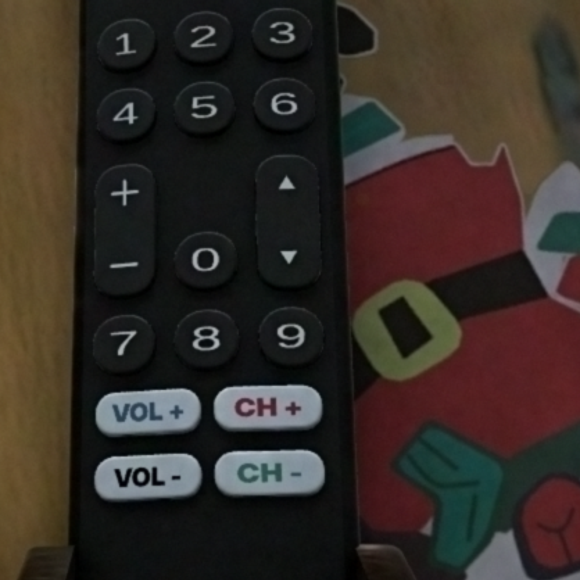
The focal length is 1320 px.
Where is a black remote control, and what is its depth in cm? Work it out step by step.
Position in the image: (243, 272)
Edges: (70, 373), (352, 373)
Span in pixels = 352 - 70 = 282 px
Real span ~ 3.7 cm
Depth = focal length * real span / span in pixels = 1320 * 3.7 / 282 = 17.3 cm
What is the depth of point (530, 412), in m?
0.207
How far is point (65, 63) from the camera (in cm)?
22.1
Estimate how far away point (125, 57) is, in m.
0.185
